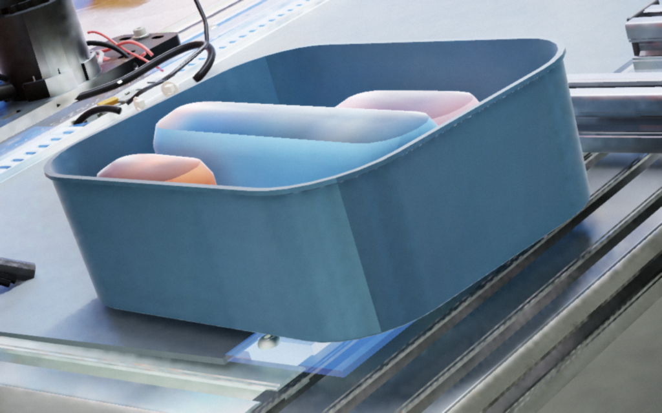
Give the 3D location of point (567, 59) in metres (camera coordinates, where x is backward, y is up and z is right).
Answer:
(-0.947, 0.083, 0.133)

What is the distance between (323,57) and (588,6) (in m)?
0.250

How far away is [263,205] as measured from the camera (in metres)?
0.649

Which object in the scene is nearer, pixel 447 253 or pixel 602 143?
pixel 447 253

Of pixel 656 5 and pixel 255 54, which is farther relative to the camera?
pixel 255 54

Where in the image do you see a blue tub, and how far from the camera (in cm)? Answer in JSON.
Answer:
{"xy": [351, 254], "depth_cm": 64.5}

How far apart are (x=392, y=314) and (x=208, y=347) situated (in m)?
0.095

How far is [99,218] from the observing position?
743 mm

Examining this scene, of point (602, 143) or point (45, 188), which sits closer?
point (602, 143)

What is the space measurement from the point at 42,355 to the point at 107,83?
16.40 inches

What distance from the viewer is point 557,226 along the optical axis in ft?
2.331

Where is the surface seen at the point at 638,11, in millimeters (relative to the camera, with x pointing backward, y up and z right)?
(-895, 103, 163)

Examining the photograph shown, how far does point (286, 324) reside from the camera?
2.216 ft

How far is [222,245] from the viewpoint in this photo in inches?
26.85

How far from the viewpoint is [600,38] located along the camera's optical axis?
0.967m

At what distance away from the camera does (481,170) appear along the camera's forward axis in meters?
0.676

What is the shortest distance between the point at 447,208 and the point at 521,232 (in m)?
0.046

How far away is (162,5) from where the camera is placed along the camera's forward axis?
139.1 centimetres
